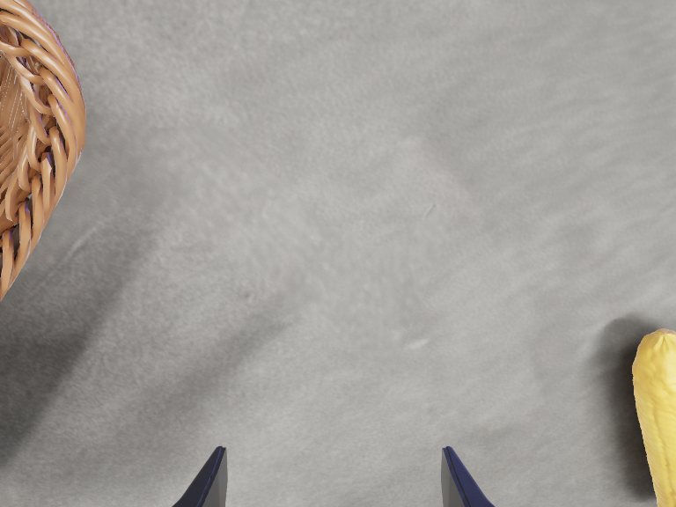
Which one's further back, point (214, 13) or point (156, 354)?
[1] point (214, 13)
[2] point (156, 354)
2

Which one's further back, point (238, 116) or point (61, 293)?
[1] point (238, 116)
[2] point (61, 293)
2

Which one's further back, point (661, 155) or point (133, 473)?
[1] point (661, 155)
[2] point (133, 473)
2

